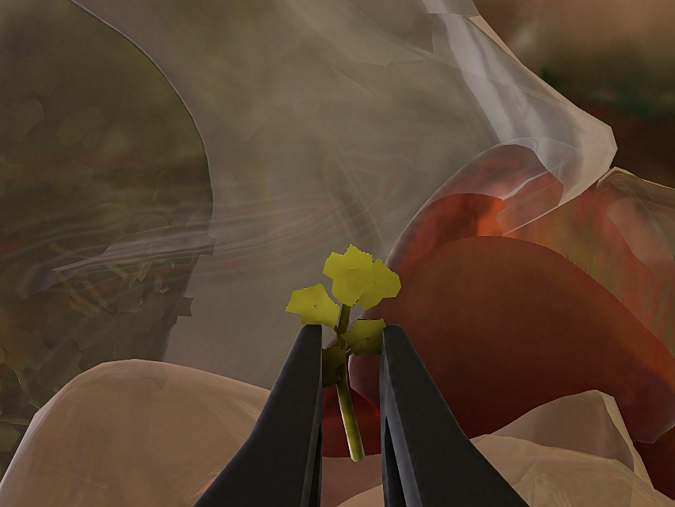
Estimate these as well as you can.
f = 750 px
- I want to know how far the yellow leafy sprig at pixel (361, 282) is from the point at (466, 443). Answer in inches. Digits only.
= 1.4
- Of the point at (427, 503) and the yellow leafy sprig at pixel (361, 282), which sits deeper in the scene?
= yellow leafy sprig at pixel (361, 282)
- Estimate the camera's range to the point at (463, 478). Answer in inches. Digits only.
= 3.4
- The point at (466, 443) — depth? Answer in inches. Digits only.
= 3.6
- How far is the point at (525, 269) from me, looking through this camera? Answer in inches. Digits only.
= 7.9
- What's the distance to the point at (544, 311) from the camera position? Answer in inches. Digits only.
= 7.8
